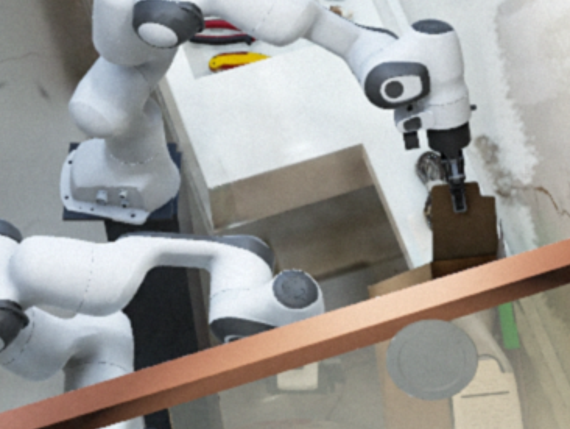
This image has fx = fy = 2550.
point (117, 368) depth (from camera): 4.13 meters
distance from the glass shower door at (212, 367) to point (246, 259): 0.63 meters
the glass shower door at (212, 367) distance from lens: 3.35 meters
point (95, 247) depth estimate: 3.88 meters
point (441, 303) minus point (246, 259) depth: -0.58 meters
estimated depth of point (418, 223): 4.70 meters
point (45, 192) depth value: 5.88 meters
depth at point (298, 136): 4.82 meters
